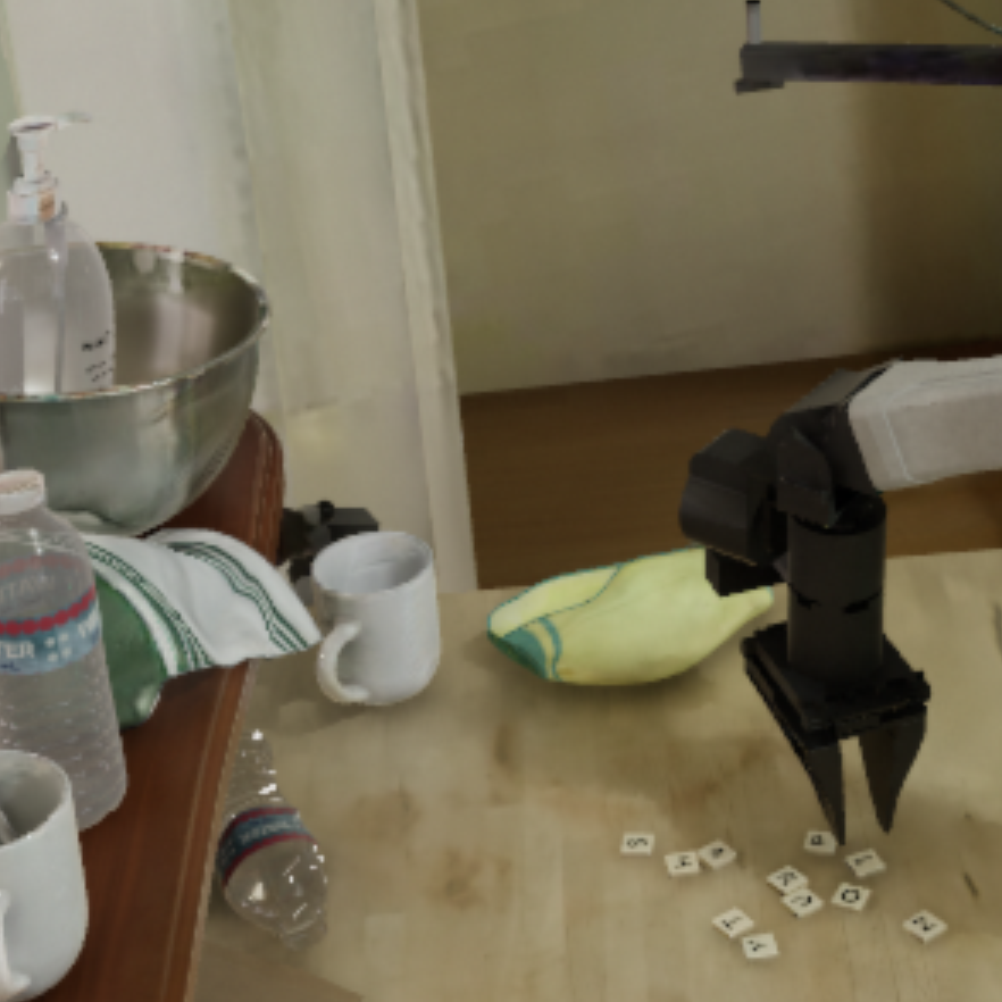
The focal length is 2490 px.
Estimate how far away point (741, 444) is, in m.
1.47
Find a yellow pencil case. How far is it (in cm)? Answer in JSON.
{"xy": [598, 632], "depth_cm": 167.1}
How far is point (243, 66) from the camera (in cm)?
287.3
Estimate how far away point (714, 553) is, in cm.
152.7
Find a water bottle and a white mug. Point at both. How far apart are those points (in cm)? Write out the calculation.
Water bottle: pixel (18, 625), depth ≈ 125.3 cm
White mug: pixel (393, 611), depth ≈ 163.8 cm
Offset in the image plane ≈ 14.2 cm
Depth offset = 163.8 - 125.3 = 38.5 cm
Straight-line distance = sqrt(offset in the image plane^2 + depth offset^2) = sqrt(14.2^2 + 38.5^2) = 41.0 cm
